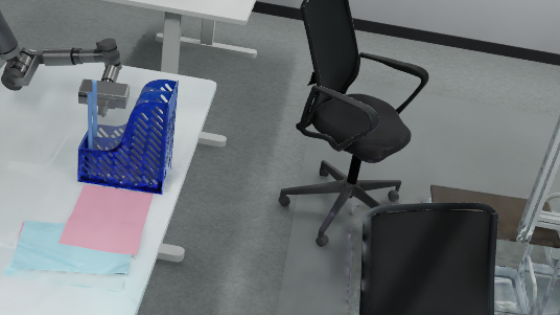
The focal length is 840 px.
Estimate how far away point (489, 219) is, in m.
2.316
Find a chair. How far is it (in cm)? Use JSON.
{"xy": [351, 131], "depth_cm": 362.8}
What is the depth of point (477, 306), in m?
2.363
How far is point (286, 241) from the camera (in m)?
3.812
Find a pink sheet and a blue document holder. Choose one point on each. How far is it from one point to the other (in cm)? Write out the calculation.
Pink sheet: at (100, 225), depth ≈ 243.1 cm
Blue document holder: at (167, 154), depth ≈ 259.6 cm
Gap in the image plane ≈ 27.9 cm
Depth gap = 259.6 − 243.1 = 16.5 cm
Distance = √(gap in the image plane² + depth gap²) = √(27.9² + 16.5²) = 32.4 cm
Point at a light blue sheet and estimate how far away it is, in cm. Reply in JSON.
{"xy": [46, 237], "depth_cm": 235.8}
